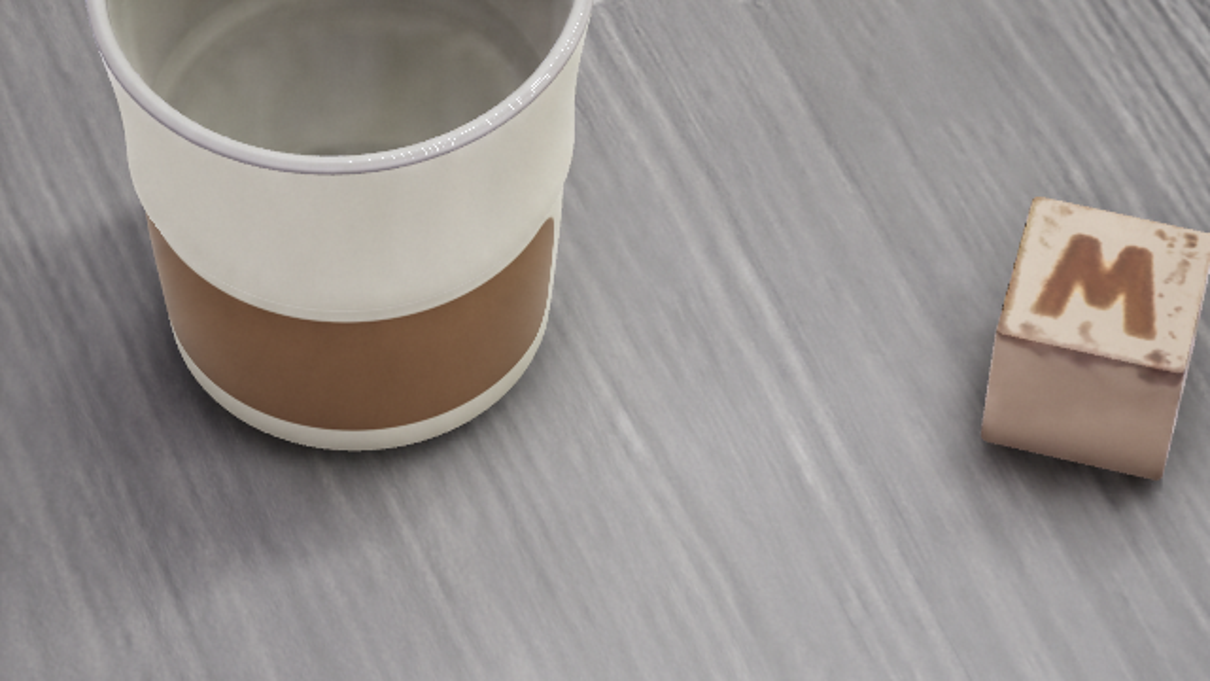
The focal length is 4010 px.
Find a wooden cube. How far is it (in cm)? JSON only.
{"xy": [1089, 277], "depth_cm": 64.8}
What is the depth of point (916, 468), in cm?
66.1
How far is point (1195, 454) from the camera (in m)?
0.663
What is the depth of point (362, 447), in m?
0.658
